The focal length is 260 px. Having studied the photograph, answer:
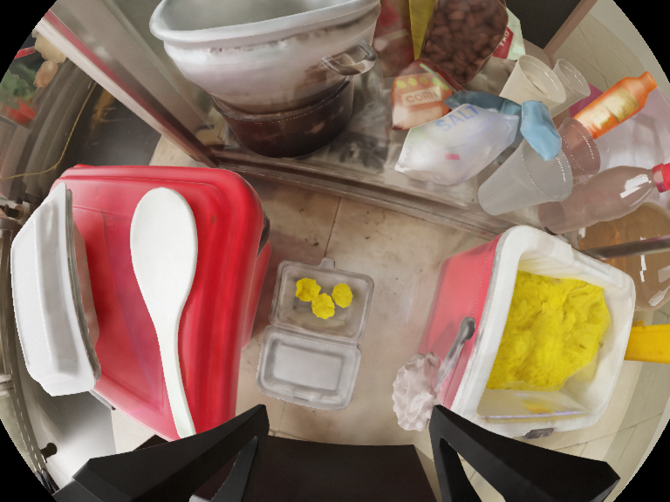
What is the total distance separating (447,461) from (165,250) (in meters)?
0.202

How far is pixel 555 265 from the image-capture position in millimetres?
242

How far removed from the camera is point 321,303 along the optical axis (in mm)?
436

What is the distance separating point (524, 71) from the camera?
0.294m

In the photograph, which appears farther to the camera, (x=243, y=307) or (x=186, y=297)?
(x=243, y=307)

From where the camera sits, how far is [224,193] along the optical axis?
0.174 metres

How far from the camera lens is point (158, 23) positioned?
0.134m

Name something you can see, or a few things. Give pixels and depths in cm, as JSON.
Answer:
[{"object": "red cooler box", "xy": [467, 278], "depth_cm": 31.3}, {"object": "white foam container", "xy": [63, 300], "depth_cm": 11.5}, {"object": "white plastic spoon", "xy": [162, 233], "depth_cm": 15.6}, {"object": "translucent plastic cup", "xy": [498, 193], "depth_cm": 30.9}, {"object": "orange bottle", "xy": [599, 126], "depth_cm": 23.5}]

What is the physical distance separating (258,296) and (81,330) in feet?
1.088

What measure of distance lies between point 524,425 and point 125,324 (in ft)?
1.430

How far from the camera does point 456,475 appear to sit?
61 millimetres

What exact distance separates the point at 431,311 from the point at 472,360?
20.8cm

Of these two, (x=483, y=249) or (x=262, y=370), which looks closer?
(x=483, y=249)

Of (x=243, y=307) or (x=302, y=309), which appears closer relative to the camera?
(x=243, y=307)

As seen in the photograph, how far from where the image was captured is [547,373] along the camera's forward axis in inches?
11.54

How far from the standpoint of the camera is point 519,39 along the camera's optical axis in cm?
29.0

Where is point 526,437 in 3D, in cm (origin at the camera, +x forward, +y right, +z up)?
(20.8, 25.0, -24.3)

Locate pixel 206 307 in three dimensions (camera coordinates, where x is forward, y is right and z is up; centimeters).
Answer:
(15.9, -8.8, -3.8)
